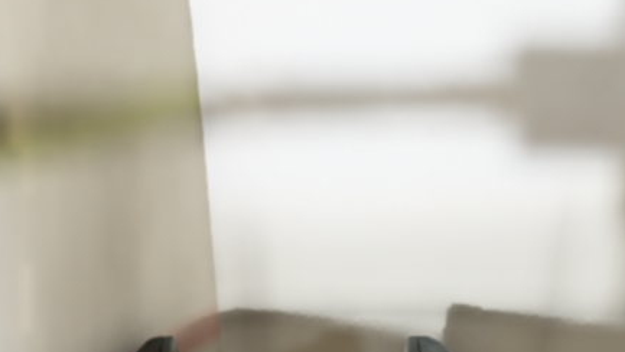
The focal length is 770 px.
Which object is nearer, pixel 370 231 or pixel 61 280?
pixel 61 280

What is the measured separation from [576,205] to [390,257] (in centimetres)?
2.6

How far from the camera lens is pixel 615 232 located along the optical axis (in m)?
0.108

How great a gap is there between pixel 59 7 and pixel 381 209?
0.162 feet

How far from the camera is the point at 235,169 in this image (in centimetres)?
10.2

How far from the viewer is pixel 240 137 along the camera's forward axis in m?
0.100

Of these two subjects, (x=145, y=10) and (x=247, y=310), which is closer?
(x=145, y=10)

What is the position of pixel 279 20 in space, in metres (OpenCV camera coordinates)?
(-0.004, -0.019, 0.096)

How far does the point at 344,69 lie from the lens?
0.098 m

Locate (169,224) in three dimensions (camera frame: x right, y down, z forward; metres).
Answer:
(-0.018, 0.006, 0.097)

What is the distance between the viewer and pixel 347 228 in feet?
0.351

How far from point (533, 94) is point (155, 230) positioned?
51mm

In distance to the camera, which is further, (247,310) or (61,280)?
(247,310)

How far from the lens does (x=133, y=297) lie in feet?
0.310

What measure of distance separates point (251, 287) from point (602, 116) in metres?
0.053

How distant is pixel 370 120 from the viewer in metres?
0.101

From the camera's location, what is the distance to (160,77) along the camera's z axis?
0.301ft

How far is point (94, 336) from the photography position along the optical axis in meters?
0.090

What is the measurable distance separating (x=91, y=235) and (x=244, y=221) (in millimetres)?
24

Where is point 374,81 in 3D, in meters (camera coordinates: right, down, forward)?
(0.008, -0.012, 0.099)

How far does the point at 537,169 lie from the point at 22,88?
0.216 feet
